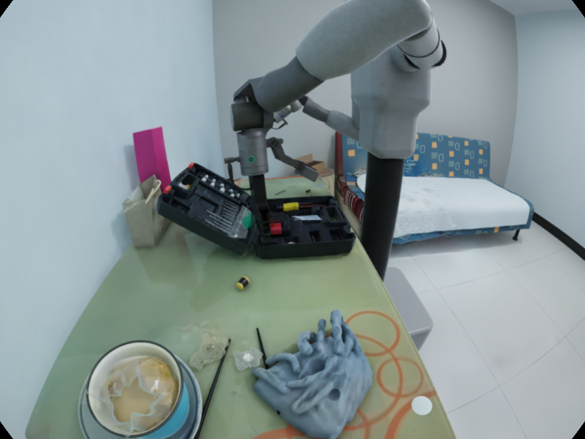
Q1. For the beige paper bag near <145, 210> and the blue grey cloth near <305, 389>, which is farther from the camera?
A1. The beige paper bag sits farther back.

Q2. How far from the camera would you say the crumpled translucent wrapper near <215, 347> is? Round it.
A2. It's 34 centimeters away.

Q3. what's the real distance the beige paper bag near <145, 210> to the black stick near <216, 376>
Round it.
A3. Estimated: 49 centimeters.

Q4. Work out which of the black stick near <216, 376> and pixel <88, 327> is closer to the camera.
A4. Pretty sure it's the black stick near <216, 376>.

Q5. How far into the scene is pixel <328, 178>, counting from the camera? Round it.
A5. 201 centimeters or so.

